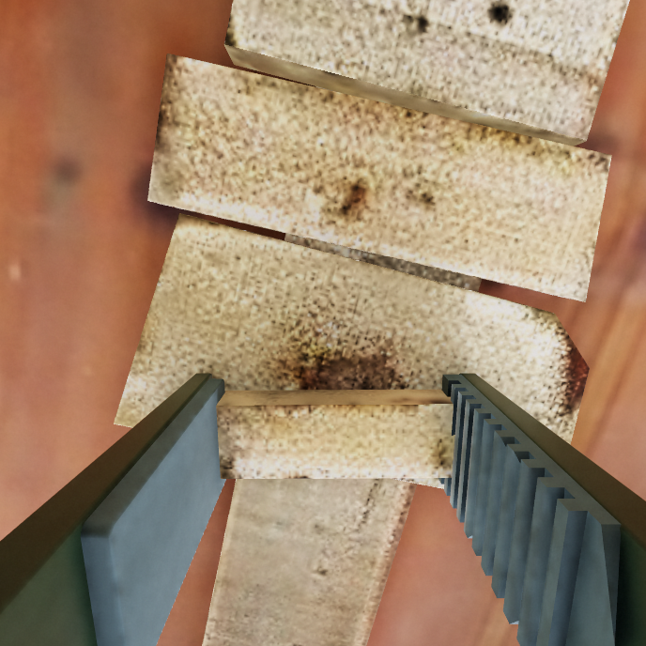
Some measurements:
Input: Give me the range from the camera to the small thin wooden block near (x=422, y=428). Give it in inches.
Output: 3.0 in
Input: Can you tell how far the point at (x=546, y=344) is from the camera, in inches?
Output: 3.3 in
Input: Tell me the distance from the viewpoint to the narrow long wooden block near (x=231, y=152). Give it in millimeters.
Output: 77 mm
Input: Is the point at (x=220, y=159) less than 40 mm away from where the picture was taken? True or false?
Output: false
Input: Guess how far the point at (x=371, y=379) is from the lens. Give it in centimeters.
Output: 8.6 cm
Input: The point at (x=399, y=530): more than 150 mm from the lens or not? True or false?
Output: false
